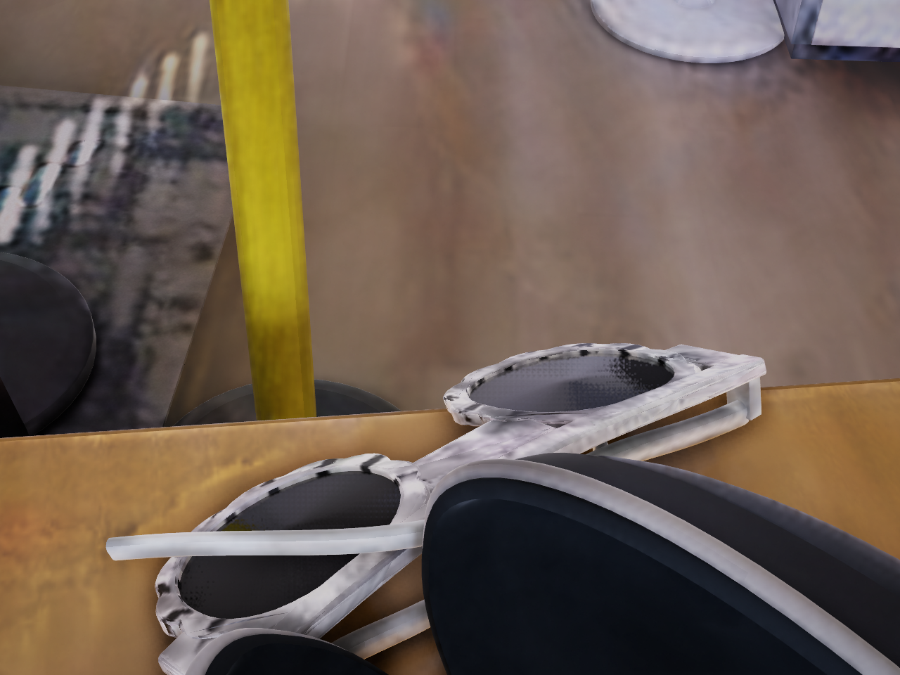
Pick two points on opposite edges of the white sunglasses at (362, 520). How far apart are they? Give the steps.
Actual span: about 10.9 cm
Edge pixels: (156, 615), (729, 353)
Apparent span = sqrt((729 - 156)^2 + (615 - 353)^2) = 630 px
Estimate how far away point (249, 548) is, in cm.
17.4
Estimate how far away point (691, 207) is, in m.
1.825
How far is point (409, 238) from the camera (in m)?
1.754
